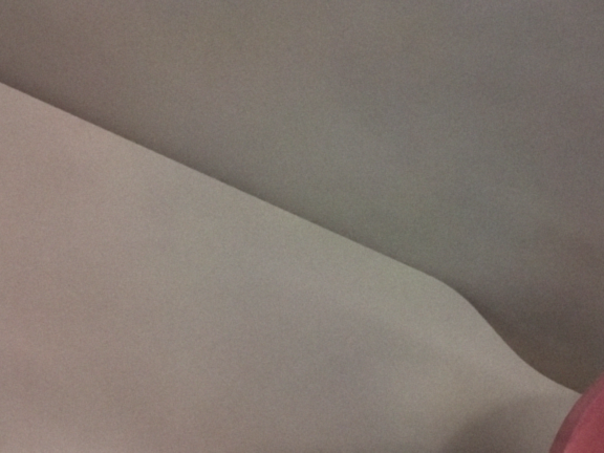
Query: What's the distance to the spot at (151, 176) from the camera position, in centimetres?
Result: 37.8 centimetres
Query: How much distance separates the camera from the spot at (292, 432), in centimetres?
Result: 32.5 centimetres
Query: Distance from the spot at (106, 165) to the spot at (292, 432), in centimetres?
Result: 13.2 centimetres
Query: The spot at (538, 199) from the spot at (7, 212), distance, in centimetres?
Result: 19.6 centimetres
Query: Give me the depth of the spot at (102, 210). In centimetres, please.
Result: 36.1 centimetres
